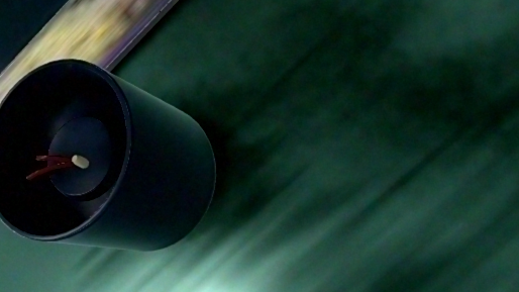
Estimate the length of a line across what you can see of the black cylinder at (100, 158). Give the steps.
Physical size ~ 5.9 cm
Edge pixels: (91, 246), (109, 72)
Apparent size = sqrt((109 - 91)**2 + (246 - 72)**2) = 175 px
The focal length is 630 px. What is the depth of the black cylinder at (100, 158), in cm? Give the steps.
Depth = focal length * physical size / apparent size = 630 * 5.9 / 175 = 21.2 cm
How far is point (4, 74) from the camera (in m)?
0.32
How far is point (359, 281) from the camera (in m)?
0.22
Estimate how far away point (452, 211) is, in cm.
21.3
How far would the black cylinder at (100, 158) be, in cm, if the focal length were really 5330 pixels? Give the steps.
Depth = focal length * physical size / apparent size = 5330 * 5.9 / 175 = 179.7 cm
